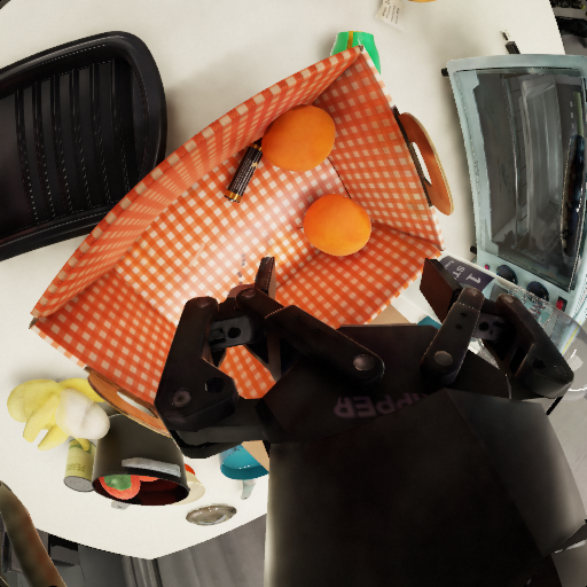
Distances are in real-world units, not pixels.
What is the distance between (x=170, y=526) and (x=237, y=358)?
54.7 centimetres

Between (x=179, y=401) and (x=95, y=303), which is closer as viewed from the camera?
(x=179, y=401)

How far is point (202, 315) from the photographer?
102 millimetres

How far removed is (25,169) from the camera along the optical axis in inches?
5.61

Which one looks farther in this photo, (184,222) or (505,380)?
(184,222)

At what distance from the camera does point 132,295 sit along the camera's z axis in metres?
0.22

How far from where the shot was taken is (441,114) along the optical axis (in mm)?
275

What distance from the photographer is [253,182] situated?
226mm

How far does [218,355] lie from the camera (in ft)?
0.38

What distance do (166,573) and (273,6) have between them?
203.8cm

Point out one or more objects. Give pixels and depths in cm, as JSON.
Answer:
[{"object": "orange fruit", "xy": [345, 234], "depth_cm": 22.3}, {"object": "glass pot lid", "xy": [220, 513], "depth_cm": 45.1}, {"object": "small battery", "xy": [245, 173], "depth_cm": 20.7}, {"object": "yellow toy banana", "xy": [39, 407], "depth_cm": 18.3}]

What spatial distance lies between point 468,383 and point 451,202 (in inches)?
5.12

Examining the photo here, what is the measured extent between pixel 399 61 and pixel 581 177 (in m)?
0.22

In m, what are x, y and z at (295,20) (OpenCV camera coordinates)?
(0.002, -0.248, 0.174)

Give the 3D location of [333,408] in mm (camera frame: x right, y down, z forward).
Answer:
(10, 30, 69)

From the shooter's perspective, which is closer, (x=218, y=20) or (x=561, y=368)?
(x=561, y=368)

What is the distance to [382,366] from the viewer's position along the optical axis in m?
0.07

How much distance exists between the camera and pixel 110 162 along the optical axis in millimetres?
178
